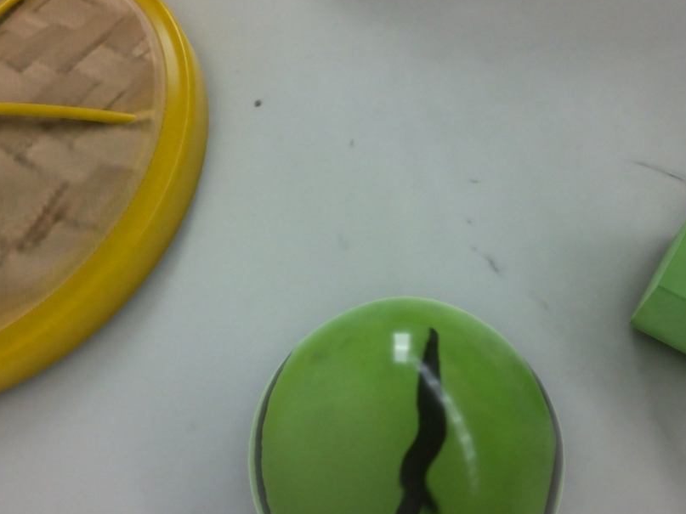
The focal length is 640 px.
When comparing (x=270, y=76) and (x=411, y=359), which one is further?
(x=270, y=76)

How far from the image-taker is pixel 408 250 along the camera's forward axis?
22.5 centimetres

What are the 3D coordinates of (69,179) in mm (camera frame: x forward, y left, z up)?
(234, 102, 29)

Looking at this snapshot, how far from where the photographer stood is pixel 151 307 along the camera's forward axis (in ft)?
0.764

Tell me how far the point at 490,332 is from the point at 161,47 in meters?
0.186

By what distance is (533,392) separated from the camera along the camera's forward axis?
0.140 metres

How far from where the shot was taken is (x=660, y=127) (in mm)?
229

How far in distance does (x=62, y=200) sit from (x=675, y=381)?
21.4cm

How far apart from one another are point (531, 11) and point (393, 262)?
0.122m

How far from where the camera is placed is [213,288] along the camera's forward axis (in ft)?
0.760

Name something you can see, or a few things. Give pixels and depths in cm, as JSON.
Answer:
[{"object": "green toy watermelon", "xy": [380, 423], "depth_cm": 12.7}]

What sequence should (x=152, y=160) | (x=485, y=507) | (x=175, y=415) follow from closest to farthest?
(x=485, y=507) < (x=175, y=415) < (x=152, y=160)

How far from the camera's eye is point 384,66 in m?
0.261

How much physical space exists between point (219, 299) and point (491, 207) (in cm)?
10.3

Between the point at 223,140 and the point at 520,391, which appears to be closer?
the point at 520,391

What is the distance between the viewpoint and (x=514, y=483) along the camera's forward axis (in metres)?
0.128

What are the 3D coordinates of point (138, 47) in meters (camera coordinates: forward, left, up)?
(0.258, 0.084, 0.086)

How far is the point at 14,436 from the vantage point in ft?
0.724
